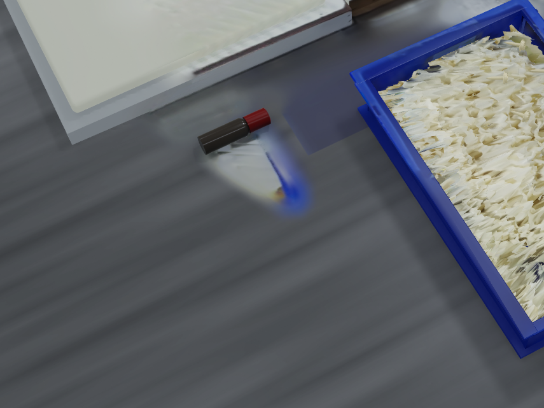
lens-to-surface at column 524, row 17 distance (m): 1.95
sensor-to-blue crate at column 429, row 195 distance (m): 1.78
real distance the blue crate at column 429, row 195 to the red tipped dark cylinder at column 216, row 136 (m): 0.40
